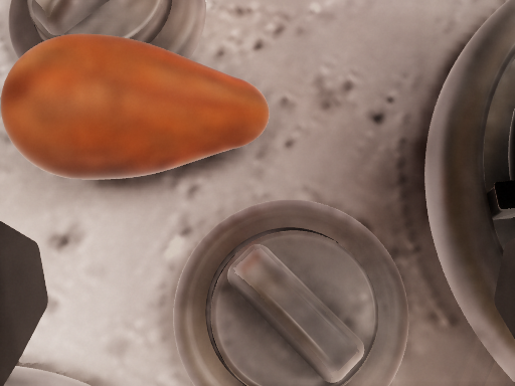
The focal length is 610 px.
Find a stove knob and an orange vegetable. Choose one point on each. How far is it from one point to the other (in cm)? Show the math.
Stove knob: at (306, 324), depth ≈ 11.9 cm
Orange vegetable: at (148, 110), depth ≈ 12.7 cm
Offset across the image ≈ 5.4 cm
Depth offset = 12.7 − 11.9 = 0.8 cm
Straight-line distance = √(offset across the image² + depth offset²) = √(5.4² + 0.8²) = 5.5 cm
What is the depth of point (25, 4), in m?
0.163
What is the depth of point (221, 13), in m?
0.166
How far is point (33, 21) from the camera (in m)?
0.155
